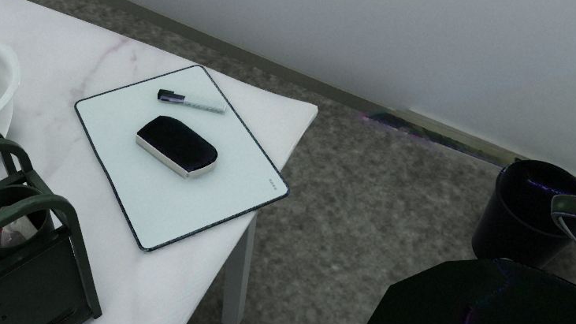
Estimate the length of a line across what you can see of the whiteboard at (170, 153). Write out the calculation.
Actual span ≈ 22.7 cm
Endpoints: (108, 181), (243, 121)
Span in the image = √((243 - 108)² + (181 - 121)²) = 148 px
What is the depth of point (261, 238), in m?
1.576
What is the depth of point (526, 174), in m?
1.488
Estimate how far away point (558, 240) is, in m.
1.328
